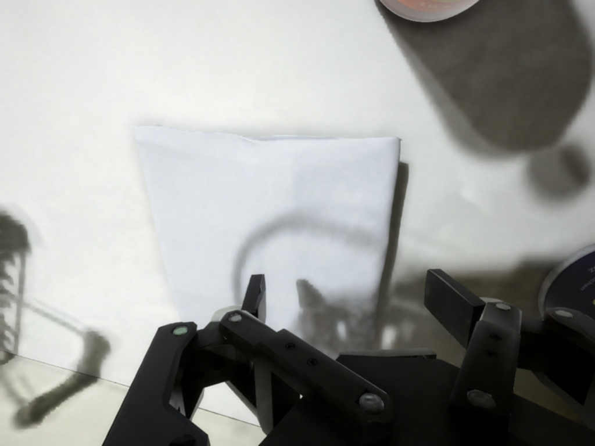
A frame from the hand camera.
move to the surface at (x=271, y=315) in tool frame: Left 4 centimetres / down 5 centimetres / forward 5 centimetres
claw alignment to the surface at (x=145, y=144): Left 12 centimetres / up 7 centimetres
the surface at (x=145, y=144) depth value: 19 centimetres
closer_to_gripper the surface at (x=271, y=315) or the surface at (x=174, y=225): The surface at (x=271, y=315)
